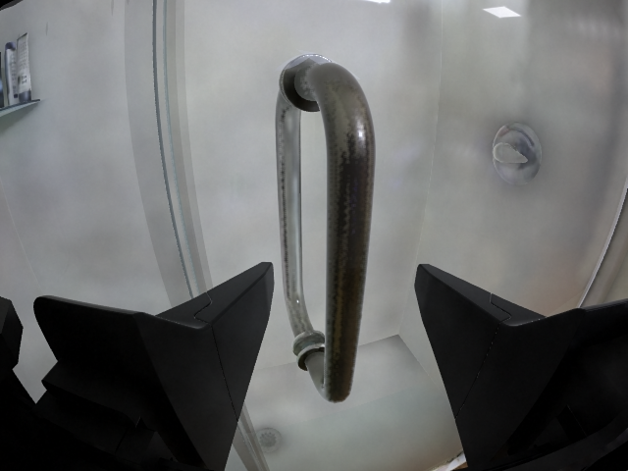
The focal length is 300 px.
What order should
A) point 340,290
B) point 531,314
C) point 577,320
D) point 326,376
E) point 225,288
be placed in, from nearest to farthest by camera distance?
1. point 577,320
2. point 531,314
3. point 225,288
4. point 340,290
5. point 326,376

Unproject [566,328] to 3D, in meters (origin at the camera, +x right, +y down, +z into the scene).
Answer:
(0.043, 0.016, 0.036)

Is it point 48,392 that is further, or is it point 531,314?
point 531,314

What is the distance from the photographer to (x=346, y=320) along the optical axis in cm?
13.6

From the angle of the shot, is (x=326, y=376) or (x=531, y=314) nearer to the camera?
(x=531, y=314)

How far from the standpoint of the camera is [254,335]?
3.36 inches

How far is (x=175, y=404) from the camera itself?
4.3cm

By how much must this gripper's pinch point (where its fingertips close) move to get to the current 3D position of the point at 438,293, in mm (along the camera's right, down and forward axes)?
(27, 3, -23)

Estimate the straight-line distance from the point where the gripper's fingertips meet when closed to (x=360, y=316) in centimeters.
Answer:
4.1

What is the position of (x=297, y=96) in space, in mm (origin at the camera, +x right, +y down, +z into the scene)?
(-8, -70, 138)

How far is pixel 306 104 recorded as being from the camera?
0.142 m

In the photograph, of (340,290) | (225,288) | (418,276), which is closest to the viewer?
(225,288)

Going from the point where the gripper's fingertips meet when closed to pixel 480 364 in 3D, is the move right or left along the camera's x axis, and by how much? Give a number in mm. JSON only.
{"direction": "right", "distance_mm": 30}

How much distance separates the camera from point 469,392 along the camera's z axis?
0.064 metres

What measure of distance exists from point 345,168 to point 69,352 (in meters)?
0.097

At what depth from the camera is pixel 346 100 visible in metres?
0.098

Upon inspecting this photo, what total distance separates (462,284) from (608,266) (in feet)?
2.353

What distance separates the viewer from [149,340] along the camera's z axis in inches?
1.50

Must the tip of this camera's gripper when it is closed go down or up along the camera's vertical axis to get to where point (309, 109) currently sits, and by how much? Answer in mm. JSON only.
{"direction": "up", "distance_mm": 80}

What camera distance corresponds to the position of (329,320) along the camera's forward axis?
14.1cm

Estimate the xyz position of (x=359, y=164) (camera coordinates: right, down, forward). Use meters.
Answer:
(0.016, -0.025, 0.102)

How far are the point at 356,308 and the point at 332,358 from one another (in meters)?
0.039

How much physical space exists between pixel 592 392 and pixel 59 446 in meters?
0.095

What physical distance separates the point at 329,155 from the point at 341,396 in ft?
0.481

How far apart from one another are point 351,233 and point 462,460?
48.34 inches

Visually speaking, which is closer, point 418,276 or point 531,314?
point 531,314

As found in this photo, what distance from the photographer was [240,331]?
0.075 meters
